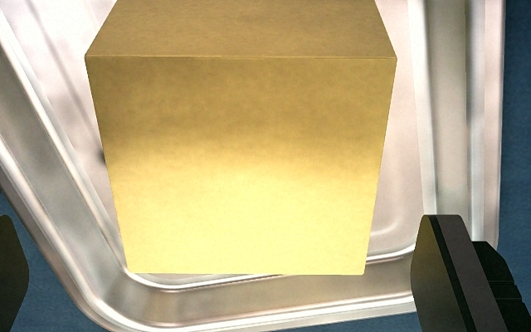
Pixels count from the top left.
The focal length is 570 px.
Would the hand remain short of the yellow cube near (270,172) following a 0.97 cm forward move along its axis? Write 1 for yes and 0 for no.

1

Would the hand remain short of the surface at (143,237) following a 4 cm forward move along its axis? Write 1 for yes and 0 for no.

0

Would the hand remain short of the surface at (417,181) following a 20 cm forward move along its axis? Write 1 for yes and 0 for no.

0

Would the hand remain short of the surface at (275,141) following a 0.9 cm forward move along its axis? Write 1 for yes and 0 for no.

1

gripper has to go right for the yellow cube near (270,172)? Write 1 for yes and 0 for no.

1

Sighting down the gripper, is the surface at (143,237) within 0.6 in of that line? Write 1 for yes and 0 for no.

0

